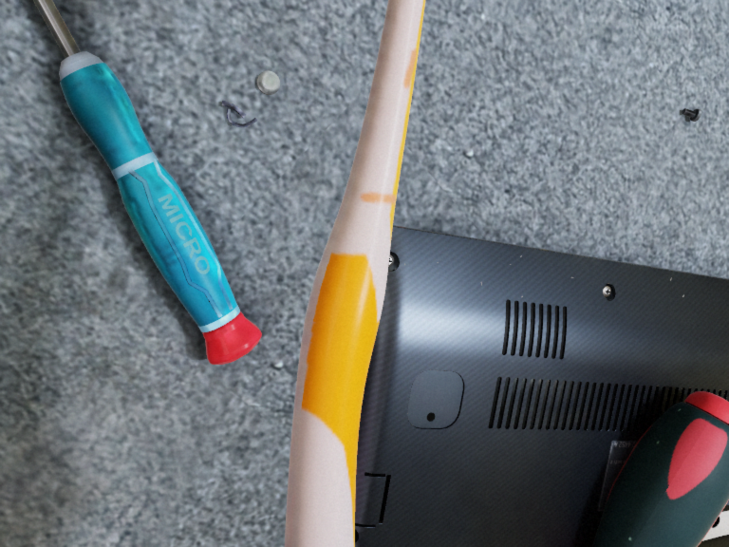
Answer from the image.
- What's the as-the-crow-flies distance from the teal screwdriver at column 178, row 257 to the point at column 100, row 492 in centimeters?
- 7.2 centimetres
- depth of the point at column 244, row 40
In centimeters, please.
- 15.6 centimetres
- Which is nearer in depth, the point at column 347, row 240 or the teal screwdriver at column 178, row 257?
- the point at column 347, row 240
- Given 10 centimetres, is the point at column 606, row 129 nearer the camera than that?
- no
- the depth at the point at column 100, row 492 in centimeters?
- 16.0 centimetres
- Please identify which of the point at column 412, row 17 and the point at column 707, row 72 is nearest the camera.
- the point at column 412, row 17
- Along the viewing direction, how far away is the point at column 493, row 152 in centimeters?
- 18.7 centimetres
